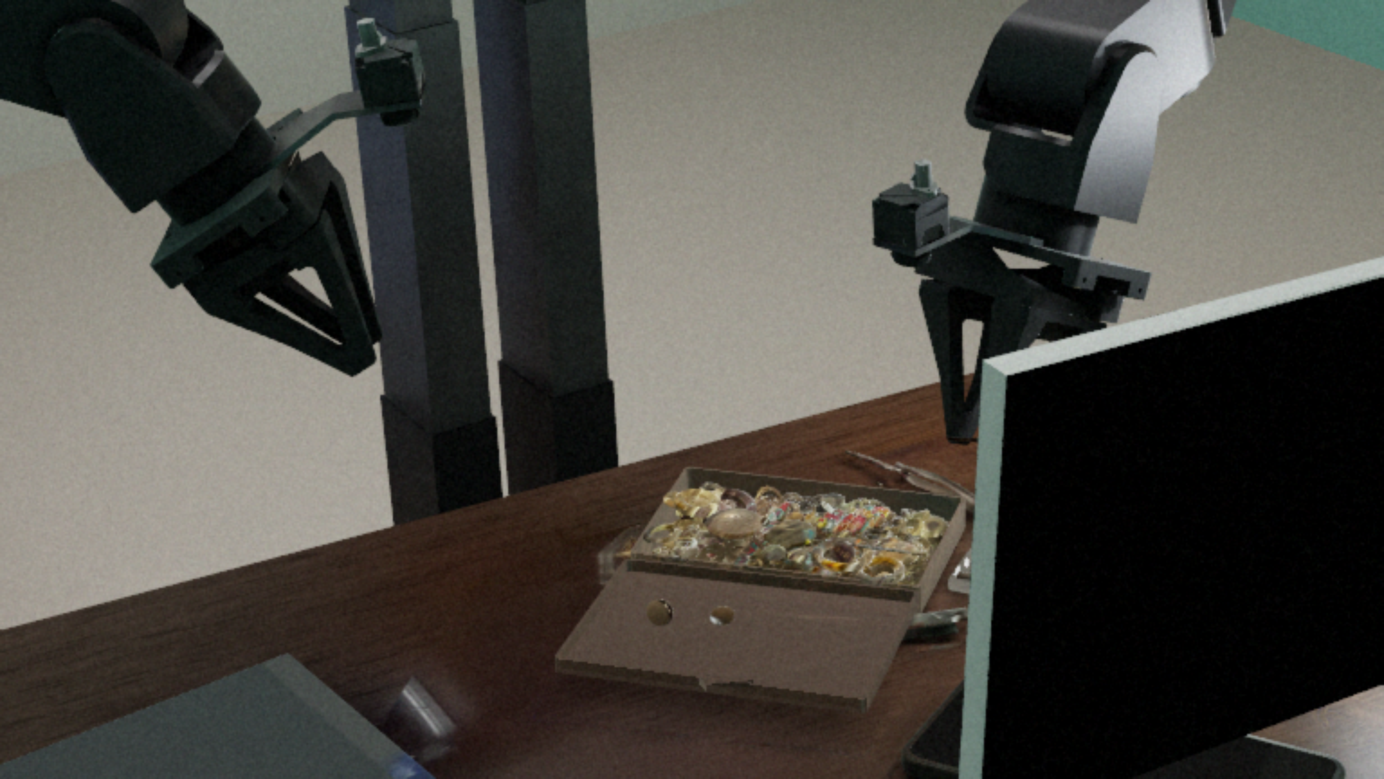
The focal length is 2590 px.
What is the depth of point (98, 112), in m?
1.086
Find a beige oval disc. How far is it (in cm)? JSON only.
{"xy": [737, 529], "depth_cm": 122.8}
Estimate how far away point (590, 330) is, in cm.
180.8
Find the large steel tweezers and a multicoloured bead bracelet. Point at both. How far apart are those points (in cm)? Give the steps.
Large steel tweezers: at (937, 489), depth ≈ 130.3 cm
Multicoloured bead bracelet: at (874, 518), depth ≈ 122.4 cm
Difference in the image plane ≈ 3.9 cm
Depth difference = 130.3 − 122.4 = 7.9 cm
Straight-line distance = √(difference in the image plane² + depth difference²) = √(3.9² + 7.9²) = 8.8 cm
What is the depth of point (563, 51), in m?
1.714
